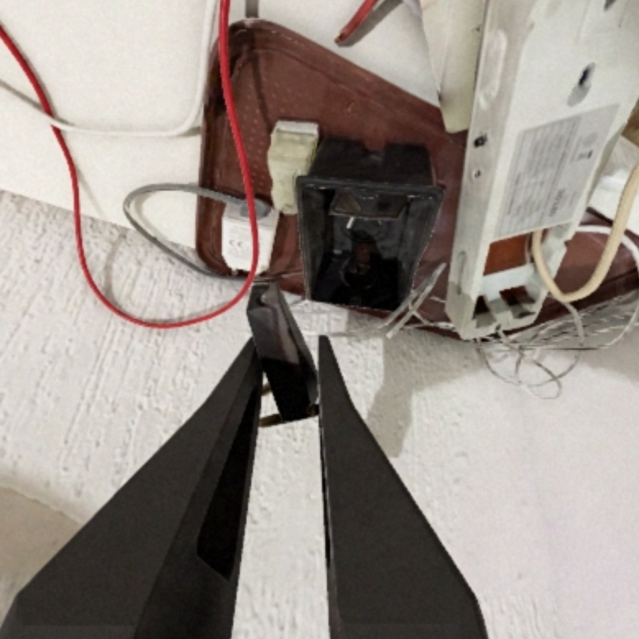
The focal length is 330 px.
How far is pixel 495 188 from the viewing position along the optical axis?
12.0cm

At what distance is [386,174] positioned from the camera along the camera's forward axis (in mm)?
143

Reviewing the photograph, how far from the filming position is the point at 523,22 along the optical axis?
0.262 feet

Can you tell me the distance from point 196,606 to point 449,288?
7.00 inches

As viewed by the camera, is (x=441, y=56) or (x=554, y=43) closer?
(x=554, y=43)

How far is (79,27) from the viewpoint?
0.128m

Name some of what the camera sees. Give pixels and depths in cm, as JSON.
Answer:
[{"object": "black box", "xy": [385, 171], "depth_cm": 14.4}, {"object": "white emergency light housing", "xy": [610, 35], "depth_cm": 8.3}, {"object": "black plug", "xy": [271, 344], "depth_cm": 10.2}]

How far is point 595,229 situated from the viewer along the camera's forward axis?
165mm

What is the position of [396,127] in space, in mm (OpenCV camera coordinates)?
(38, -96, 148)

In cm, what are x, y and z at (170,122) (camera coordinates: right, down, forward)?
(-8.0, -10.9, 16.5)

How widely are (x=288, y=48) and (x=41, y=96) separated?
13.2cm

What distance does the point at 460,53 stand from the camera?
108mm

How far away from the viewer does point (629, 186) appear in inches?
3.84

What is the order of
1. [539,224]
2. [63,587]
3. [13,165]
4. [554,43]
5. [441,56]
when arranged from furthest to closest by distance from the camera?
[13,165] → [539,224] → [441,56] → [554,43] → [63,587]

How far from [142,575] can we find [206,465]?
0.061 ft

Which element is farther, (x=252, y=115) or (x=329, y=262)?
(x=329, y=262)

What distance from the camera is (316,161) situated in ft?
0.487

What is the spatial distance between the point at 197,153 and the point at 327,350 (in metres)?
0.149
